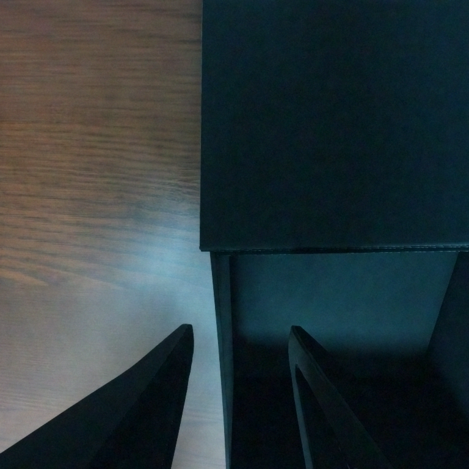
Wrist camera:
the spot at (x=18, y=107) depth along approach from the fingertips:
9.3 cm
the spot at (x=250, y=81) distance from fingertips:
12.1 cm
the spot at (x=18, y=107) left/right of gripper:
Left
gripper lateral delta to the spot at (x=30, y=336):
Left: 22.4 cm
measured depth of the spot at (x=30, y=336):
21.6 cm
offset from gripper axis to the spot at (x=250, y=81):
Right: 0.3 cm and up: 11.2 cm
